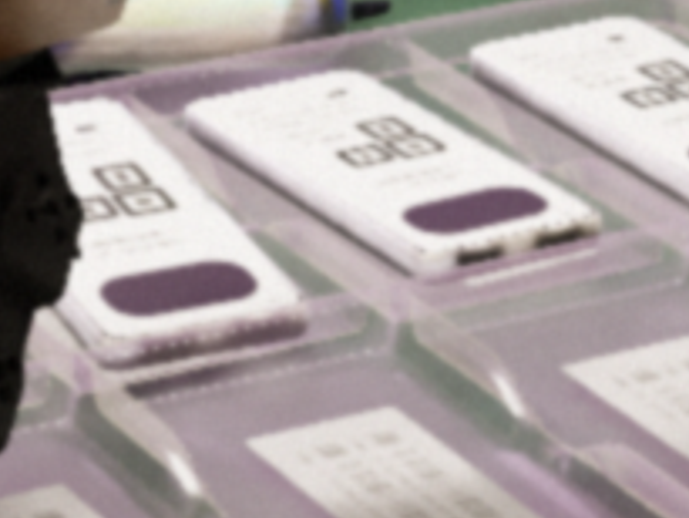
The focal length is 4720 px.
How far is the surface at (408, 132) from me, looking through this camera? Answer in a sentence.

The range from the camera to the surface at (408, 132) is 4.6 ft.

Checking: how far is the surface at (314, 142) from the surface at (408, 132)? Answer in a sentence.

As the crow flies, the surface at (314, 142) to the surface at (408, 132) is 0.1 ft.

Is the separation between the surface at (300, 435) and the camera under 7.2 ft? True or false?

true

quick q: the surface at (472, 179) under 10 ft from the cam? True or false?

true

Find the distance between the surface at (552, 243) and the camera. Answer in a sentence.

The z-distance from the camera to the surface at (552, 243) is 4.4 ft.

